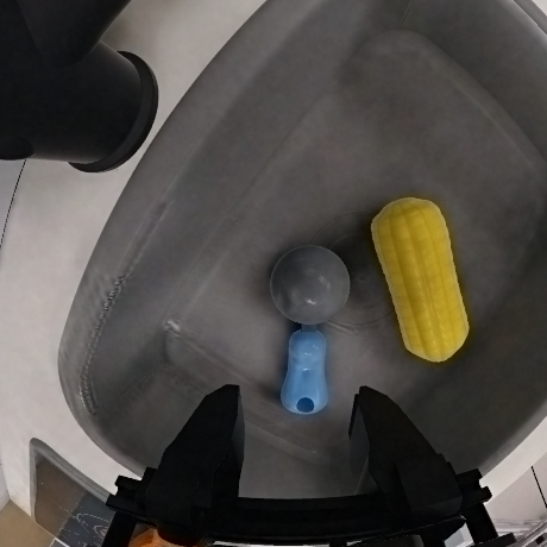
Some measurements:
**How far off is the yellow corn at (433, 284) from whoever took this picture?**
Roughly 102 millimeters from the viewpoint.

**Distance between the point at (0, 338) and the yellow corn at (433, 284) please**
Best guess: 193 millimeters.

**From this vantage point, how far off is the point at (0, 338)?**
It's about 94 millimeters away.

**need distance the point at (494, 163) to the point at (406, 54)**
roughly 73 millimeters

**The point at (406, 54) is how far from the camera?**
The camera is 105 millimeters from the point at (406, 54).

